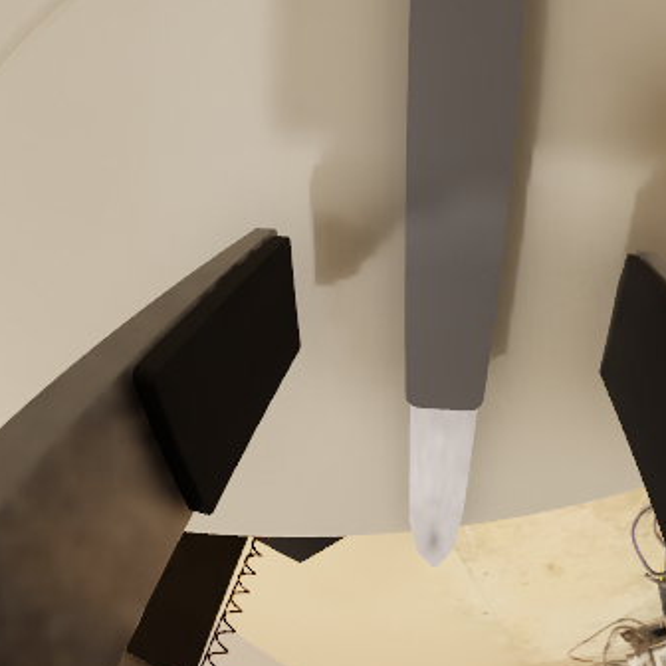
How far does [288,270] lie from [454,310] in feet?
0.099

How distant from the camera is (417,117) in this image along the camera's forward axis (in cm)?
6.3

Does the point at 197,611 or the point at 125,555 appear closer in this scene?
the point at 125,555

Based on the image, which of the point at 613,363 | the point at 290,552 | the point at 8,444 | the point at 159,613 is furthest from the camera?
the point at 290,552

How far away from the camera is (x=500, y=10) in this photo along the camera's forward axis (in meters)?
0.050

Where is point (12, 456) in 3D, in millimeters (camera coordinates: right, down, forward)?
(-27, 11, 31)

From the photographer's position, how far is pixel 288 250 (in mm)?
75

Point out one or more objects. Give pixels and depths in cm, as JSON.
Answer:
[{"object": "knife", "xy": [446, 209], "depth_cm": 6.9}]

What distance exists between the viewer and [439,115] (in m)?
0.061

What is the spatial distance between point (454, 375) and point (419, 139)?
0.045 metres

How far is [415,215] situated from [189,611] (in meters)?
0.906

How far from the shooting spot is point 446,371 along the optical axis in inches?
3.36

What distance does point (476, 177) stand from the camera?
6.5 cm

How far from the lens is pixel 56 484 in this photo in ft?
0.106

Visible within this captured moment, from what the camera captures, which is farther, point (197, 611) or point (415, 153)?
point (197, 611)

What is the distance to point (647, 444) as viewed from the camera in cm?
5.0

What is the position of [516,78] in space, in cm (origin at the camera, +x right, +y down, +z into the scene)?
(2.6, -3.8, 5.5)

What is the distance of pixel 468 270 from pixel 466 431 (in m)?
0.043
